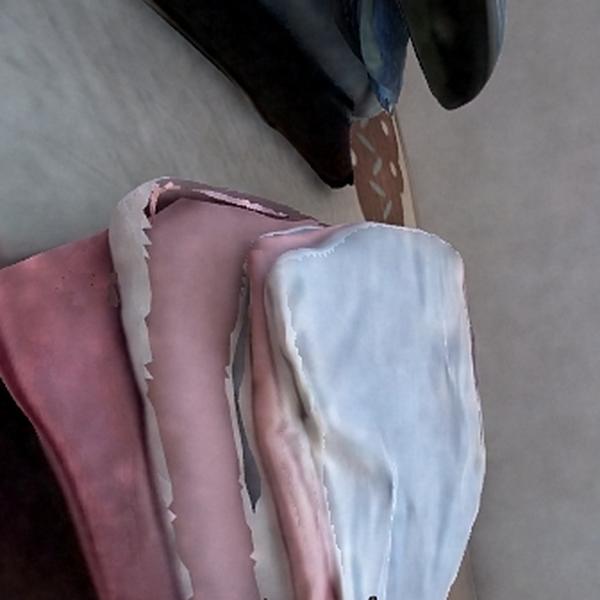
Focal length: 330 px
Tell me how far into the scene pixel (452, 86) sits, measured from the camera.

In camera coordinates, pixel (452, 86) has a depth of 18.0 cm.

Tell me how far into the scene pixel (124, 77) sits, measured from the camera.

In camera coordinates, pixel (124, 77) has a depth of 17.6 cm.

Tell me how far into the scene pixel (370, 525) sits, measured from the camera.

In camera coordinates, pixel (370, 525) has a depth of 12.7 cm.

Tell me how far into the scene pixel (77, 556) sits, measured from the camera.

In camera coordinates, pixel (77, 556) has a depth of 9.4 cm.

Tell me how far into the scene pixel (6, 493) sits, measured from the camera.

In camera coordinates, pixel (6, 493) has a depth of 9.6 cm.

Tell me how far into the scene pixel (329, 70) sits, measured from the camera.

In camera coordinates, pixel (329, 70) has a depth of 24.1 cm.

